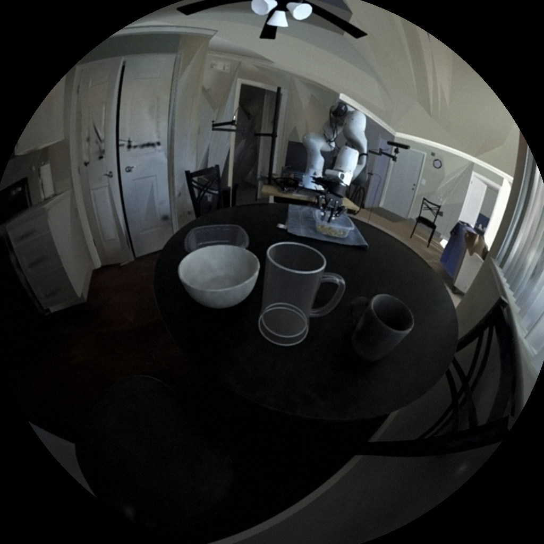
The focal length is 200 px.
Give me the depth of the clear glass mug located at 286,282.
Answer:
0.260 meters.
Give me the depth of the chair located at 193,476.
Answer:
0.263 meters.
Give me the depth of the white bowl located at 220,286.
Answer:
0.433 meters.
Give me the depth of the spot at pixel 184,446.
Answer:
0.328 meters.
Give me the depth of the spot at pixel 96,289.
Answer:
1.308 meters.
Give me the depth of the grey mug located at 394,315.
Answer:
0.308 meters.
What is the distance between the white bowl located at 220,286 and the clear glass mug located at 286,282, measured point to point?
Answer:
Around 0.220 meters.
